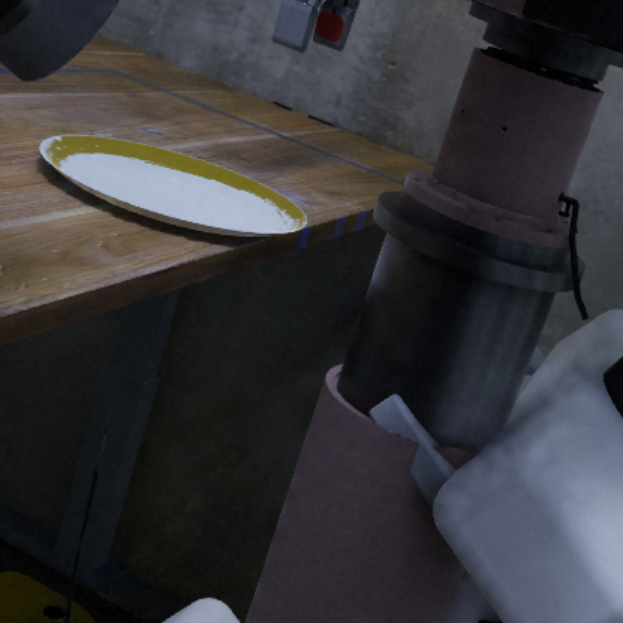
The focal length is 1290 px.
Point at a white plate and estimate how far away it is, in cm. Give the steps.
Location: (199, 208)
Opposite edges: (39, 149), (305, 225)
Apparent size = √((305 - 39)² + (225 - 149)²) = 277 px
True size ≈ 25.9 cm
Depth = focal length × true size / apparent size = 1290 × 25.9 / 277 = 120.6 cm
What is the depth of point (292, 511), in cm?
100.4
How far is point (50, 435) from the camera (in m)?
2.211
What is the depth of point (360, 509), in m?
0.959
